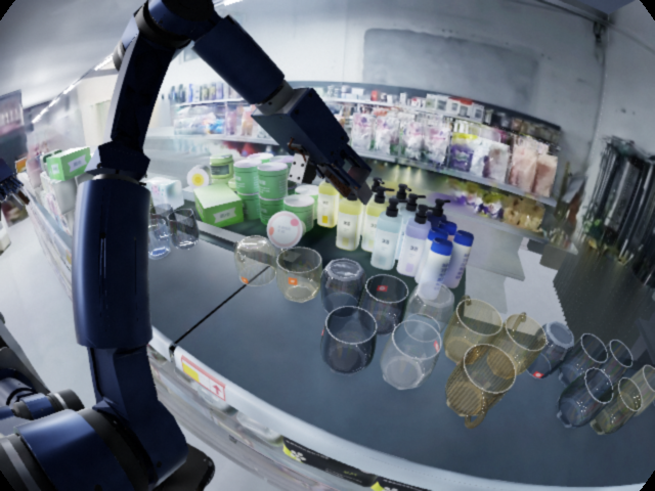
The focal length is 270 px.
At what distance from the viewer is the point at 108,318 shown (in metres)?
0.122

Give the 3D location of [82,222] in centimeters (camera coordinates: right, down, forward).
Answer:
(-15.1, -1.4, 12.1)

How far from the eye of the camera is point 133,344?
0.434ft

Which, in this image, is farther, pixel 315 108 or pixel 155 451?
pixel 315 108

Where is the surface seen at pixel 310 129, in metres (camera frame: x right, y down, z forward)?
(-0.017, -0.116, 0.256)

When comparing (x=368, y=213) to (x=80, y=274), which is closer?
(x=80, y=274)

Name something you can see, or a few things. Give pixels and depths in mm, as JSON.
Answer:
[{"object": "dark grey glass cup", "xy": [340, 346], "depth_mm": 354}, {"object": "amber ribbed glass mug", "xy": [481, 393], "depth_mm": 277}, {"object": "clear glass cup", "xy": [403, 358], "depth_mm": 335}]

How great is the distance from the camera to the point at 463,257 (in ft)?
1.933

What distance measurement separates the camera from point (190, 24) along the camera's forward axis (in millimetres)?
153

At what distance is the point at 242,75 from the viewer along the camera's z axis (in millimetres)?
206

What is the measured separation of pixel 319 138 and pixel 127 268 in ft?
0.703

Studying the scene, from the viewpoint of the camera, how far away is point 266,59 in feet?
0.691

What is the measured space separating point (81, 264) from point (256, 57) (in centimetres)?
21.6

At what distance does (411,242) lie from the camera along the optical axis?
0.629 m

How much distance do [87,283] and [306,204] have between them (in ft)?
2.298

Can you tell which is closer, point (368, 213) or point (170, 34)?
point (170, 34)

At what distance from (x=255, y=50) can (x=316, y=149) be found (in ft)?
0.401

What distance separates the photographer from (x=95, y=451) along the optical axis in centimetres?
7.8
